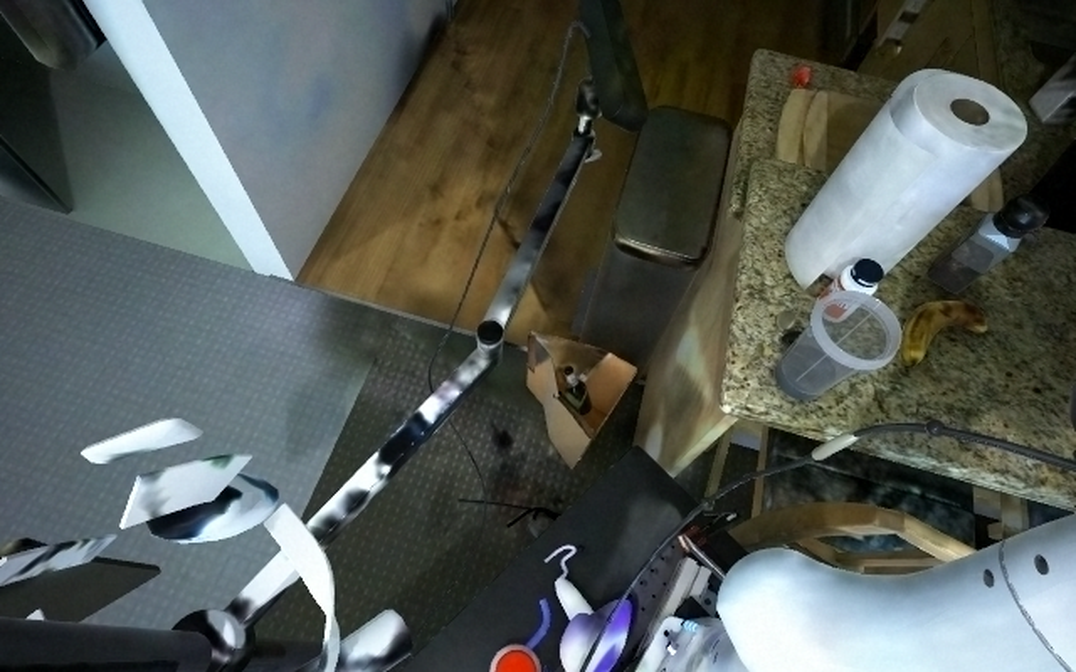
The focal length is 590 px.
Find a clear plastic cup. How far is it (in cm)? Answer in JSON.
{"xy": [846, 340], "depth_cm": 78.5}
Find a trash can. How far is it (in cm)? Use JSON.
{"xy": [651, 220], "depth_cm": 132.9}
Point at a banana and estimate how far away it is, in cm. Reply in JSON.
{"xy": [944, 311], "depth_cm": 87.3}
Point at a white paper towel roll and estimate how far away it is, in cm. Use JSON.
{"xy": [922, 141], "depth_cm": 70.8}
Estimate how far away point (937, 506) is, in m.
1.121
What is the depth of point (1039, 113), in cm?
131.1
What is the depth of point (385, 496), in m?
1.671
